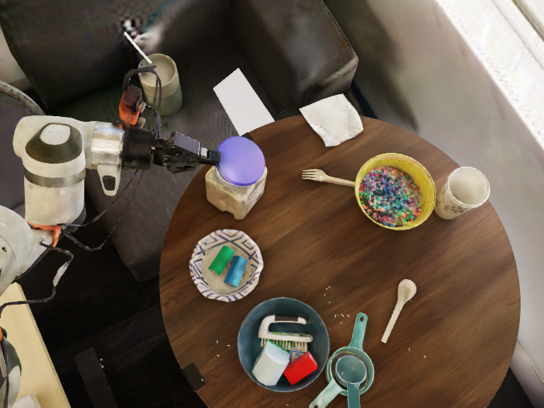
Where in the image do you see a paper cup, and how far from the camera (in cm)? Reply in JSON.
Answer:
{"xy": [467, 190], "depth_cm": 121.4}

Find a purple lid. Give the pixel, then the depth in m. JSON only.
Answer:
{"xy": [238, 171], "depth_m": 1.061}

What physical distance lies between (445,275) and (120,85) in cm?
143.7

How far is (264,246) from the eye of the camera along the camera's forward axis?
119.2 centimetres

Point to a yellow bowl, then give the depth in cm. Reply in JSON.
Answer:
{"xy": [412, 171], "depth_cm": 123.6}

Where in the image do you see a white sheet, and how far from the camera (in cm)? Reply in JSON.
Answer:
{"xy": [340, 126], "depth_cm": 130.1}

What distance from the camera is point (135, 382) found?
82.17 inches

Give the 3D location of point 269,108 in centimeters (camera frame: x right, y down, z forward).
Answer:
(-0.9, -36.4, 211.2)

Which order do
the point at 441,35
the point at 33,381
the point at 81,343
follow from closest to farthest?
the point at 33,381 → the point at 441,35 → the point at 81,343

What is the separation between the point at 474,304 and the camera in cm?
118.3

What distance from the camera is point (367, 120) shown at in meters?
1.322

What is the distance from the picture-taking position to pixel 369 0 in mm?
2057

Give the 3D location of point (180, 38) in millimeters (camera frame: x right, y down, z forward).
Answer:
(-340, -618, 2079)

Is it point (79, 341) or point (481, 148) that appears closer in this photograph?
point (481, 148)

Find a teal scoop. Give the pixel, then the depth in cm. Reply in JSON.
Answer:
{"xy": [350, 365], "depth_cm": 110.4}

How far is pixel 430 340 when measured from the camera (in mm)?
1149

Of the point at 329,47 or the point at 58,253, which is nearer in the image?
the point at 329,47

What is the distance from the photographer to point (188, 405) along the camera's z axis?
6.801 feet

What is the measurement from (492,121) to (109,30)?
49.88 inches

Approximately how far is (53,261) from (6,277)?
1637 millimetres

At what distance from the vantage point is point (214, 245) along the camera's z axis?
1.172 m

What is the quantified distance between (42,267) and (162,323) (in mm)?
534
